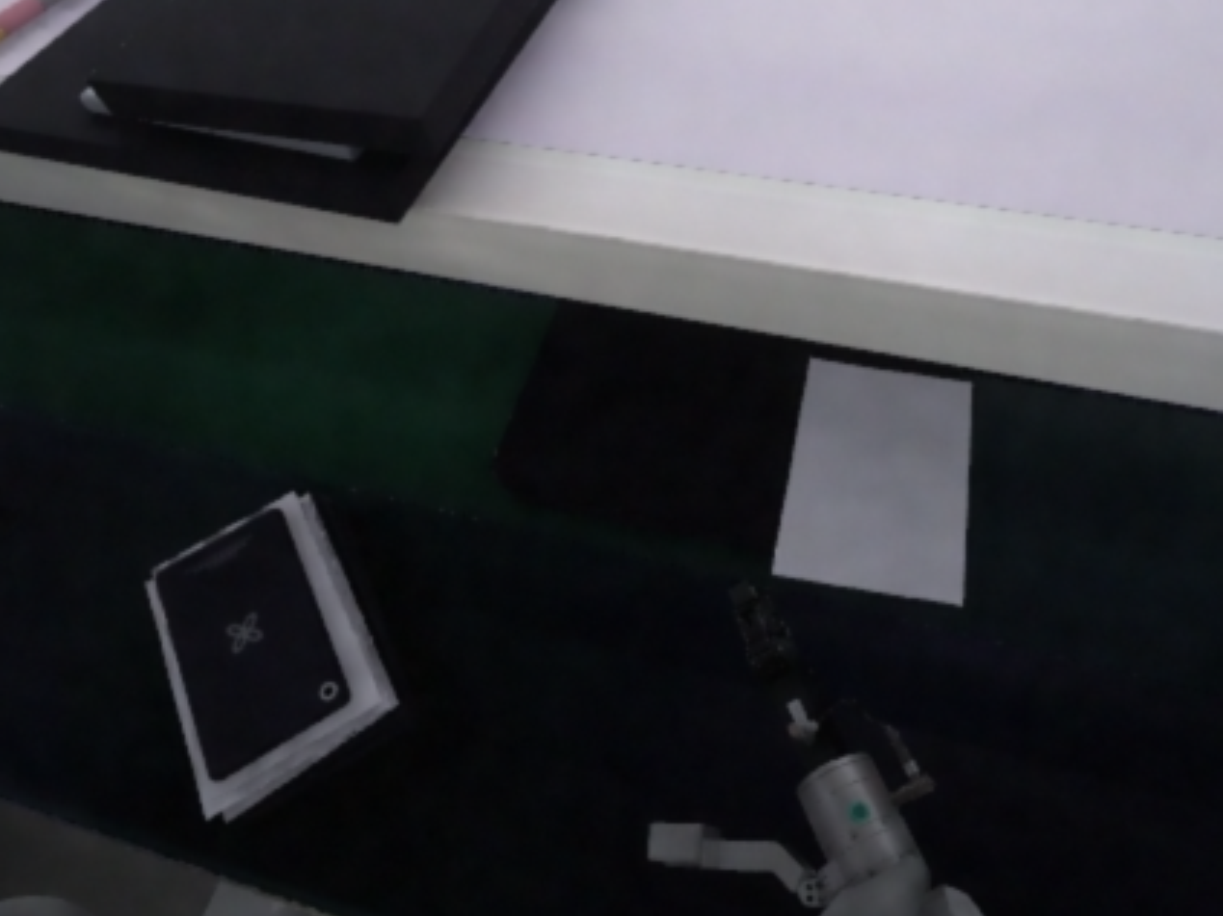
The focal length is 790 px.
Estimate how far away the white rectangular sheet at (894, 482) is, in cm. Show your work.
Physical span ≈ 16.0 cm
Edges: (792, 466), (967, 494)
Apparent span = √((967 - 792)² + (494 - 466)²) = 177 px
Depth = focal length · physical span / apparent span = 790 · 16.0 / 177 = 71.4 cm
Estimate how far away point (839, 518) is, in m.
0.71
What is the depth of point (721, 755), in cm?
68.5
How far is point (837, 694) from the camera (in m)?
0.70
